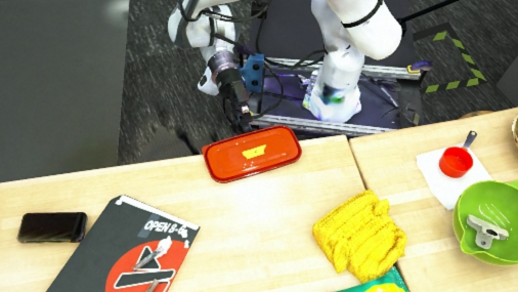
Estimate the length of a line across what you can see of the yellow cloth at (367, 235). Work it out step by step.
True span ≈ 17.1 cm
Opposite edges: (327, 260), (392, 221)
Span in pixels = √((392 - 327)² + (260 - 221)²) = 76 px
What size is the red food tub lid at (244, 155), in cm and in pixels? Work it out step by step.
True span ≈ 23.9 cm
Opposite edges: (206, 166), (297, 140)
Span in pixels = √((297 - 206)² + (166 - 140)²) = 95 px
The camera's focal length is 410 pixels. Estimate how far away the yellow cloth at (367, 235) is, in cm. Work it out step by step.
Distance from the camera = focal length × true span / span in pixels = 410 × 17.1 / 76 = 92.3 cm
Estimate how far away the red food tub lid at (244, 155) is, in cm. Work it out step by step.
Distance from the camera = focal length × true span / span in pixels = 410 × 23.9 / 95 = 103.1 cm
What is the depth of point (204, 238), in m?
0.912
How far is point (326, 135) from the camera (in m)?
1.299
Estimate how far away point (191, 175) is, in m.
0.991
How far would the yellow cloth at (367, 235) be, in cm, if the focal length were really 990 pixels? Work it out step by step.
Distance from the camera = focal length × true span / span in pixels = 990 × 17.1 / 76 = 222.8 cm
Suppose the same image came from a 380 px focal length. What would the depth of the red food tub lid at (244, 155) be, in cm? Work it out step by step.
Distance from the camera = focal length × true span / span in pixels = 380 × 23.9 / 95 = 95.6 cm
